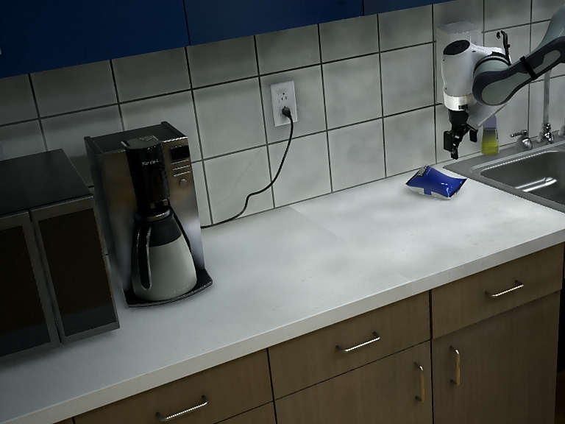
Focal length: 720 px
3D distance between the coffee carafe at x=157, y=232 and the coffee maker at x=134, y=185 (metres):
0.12
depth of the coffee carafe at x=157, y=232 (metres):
1.62
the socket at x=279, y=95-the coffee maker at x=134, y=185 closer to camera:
coffee maker
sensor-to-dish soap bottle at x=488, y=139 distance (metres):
2.40
